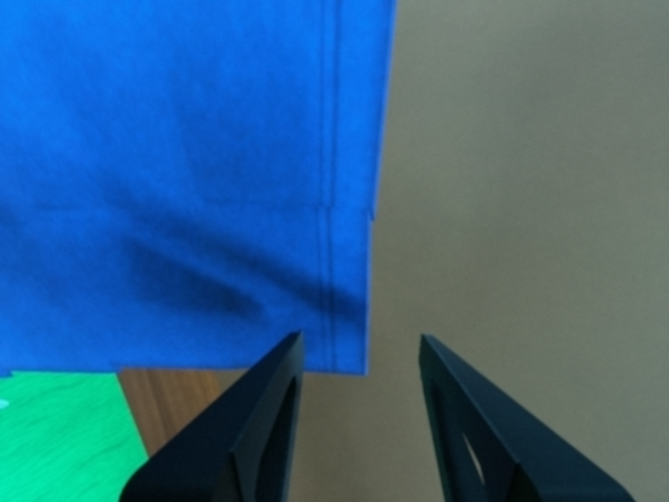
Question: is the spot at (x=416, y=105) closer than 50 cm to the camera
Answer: Yes

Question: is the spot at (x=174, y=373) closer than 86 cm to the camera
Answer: Yes

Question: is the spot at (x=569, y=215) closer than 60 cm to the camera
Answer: Yes

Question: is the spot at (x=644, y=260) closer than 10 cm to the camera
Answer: No

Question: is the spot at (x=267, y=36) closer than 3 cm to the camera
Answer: No

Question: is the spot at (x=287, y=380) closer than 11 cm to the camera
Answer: Yes

